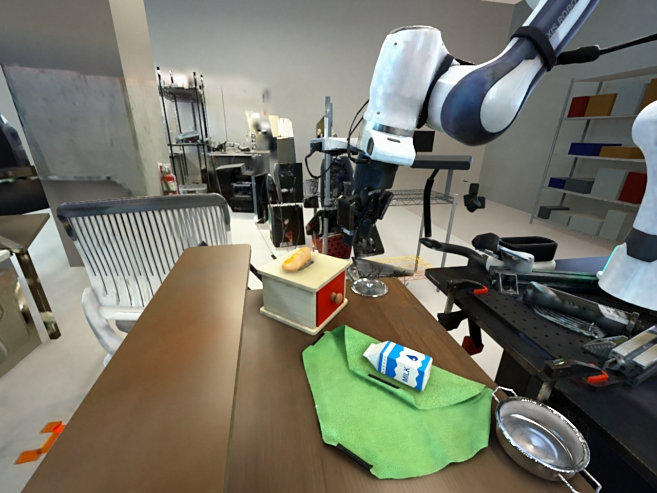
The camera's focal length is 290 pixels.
Q: As seen in the photo, which lies farther from the camera: the silver pot at pixel (x=559, y=447) or the wooden box at pixel (x=303, y=310)?
(A) the silver pot
(B) the wooden box
A: B
Q: Report the point-to-point distance between pixel (x=153, y=462) and the wooden box at pixel (x=303, y=310).
(A) 36 centimeters
(B) 71 centimeters
A: A
Q: What's the distance between the bread loaf at pixel (x=287, y=265) and the dark grey cylinder at pixel (x=599, y=325)?
(A) 13 centimeters
(B) 28 centimeters
(C) 6 centimeters
(D) 61 centimeters
A: D
Q: What's the distance from my viewpoint to the dark grey cylinder at pixel (x=599, y=325)?
(A) 27 centimeters
(B) 54 centimeters
A: B
